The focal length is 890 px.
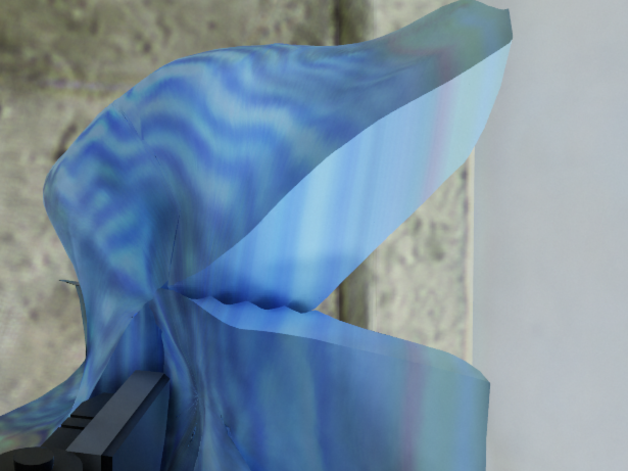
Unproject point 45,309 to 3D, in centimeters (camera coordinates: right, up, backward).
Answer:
(-7.9, -2.2, -25.7)

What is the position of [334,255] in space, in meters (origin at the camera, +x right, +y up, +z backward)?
(0.003, -0.003, -0.126)

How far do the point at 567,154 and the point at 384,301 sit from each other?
6.9 cm

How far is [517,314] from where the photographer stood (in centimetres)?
28.6

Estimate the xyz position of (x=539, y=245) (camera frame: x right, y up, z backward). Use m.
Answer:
(0.066, -0.003, -0.277)

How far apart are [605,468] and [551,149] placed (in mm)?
91

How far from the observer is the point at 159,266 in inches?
5.33

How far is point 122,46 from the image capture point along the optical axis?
0.264 metres

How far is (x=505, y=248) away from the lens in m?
0.290

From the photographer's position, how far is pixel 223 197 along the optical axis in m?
0.133

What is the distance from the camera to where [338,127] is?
0.125 m

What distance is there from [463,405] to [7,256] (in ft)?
0.630

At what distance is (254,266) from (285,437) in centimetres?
3.1

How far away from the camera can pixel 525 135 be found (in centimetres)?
28.0

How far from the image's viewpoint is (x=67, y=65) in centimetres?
25.6

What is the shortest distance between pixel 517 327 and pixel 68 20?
0.164 meters

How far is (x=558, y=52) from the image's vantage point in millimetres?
267
